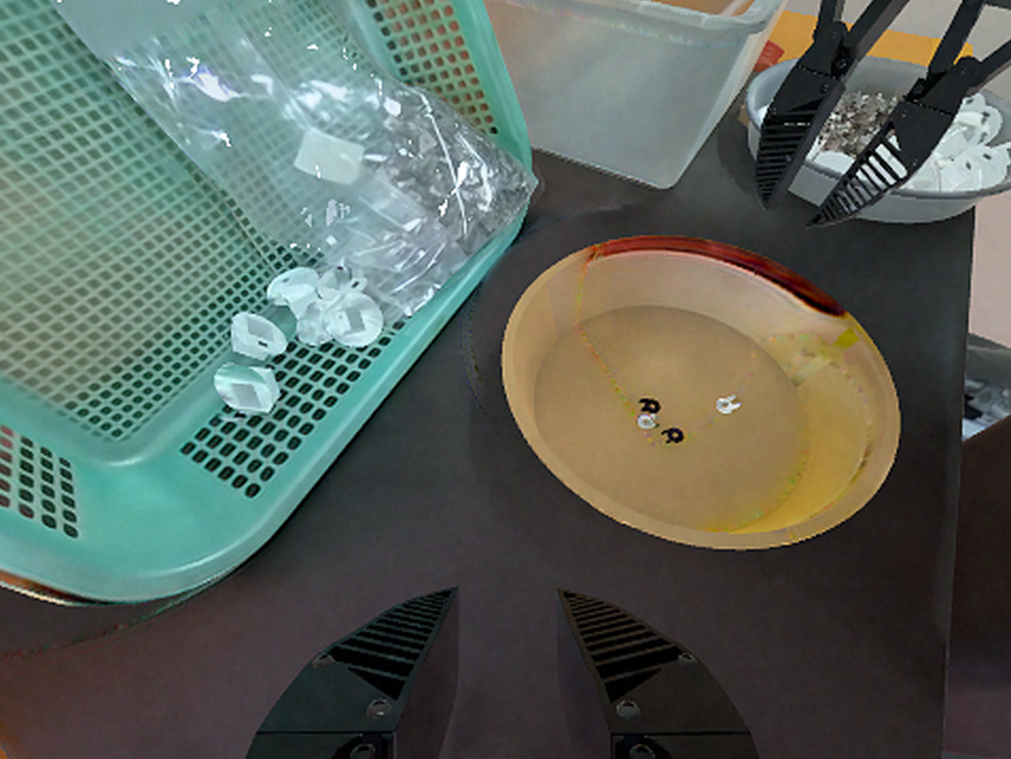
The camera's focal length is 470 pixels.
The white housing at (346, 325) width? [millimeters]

37 mm

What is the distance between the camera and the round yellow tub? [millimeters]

302 mm

